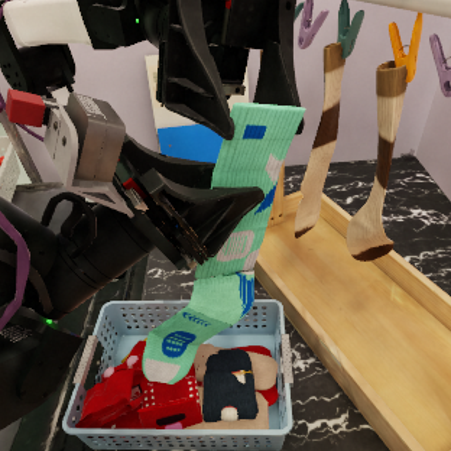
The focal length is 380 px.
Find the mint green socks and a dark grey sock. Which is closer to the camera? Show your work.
Mint green socks: at (262, 148), depth ≈ 33.9 cm
Dark grey sock: at (227, 398), depth ≈ 52.7 cm
Depths: 33.9 < 52.7
Answer: mint green socks
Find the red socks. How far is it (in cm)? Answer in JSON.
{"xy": [116, 395], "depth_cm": 48.8}
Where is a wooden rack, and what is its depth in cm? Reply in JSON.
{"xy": [421, 337], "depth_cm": 63.6}
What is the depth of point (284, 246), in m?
0.812
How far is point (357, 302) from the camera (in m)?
0.695
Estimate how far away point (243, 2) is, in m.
0.331
